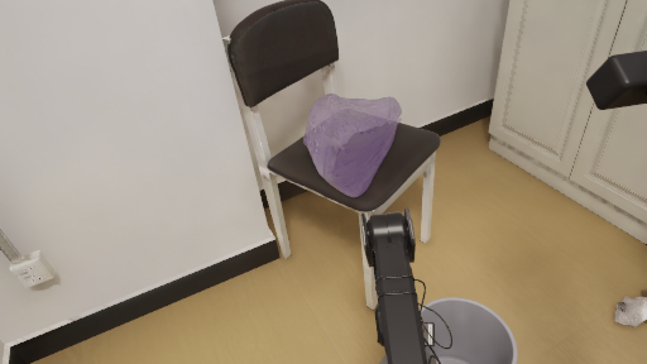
Operator: What's the depth of the purple plastic bag at (360, 135) in this frame?
A. 1.2 metres
B. 0.6 metres
Robot: A.
Operator: Compute the depth of point (181, 345) in camera coordinates.
A. 1.9 metres
B. 1.2 metres
Robot: B.
Operator: please estimate depth for the crumpled white trash at (623, 310)
A. 1.2 metres
B. 5.7 metres
C. 2.6 metres
D. 12.5 metres
Robot: A.
Operator: What's the distance to point (590, 338) from the camera position?
A. 2.0 metres
B. 1.1 metres
Robot: B.
Operator: Any idea how far the crumpled white trash at (623, 310) is from the purple plastic bag at (360, 135)?
A. 1.8 metres
B. 0.4 metres
C. 0.9 metres
D. 3.7 metres
Robot: C.
Operator: Check whether the distance from the camera to point (465, 73) exceeds 3 metres.
A. Yes
B. No
Robot: B.
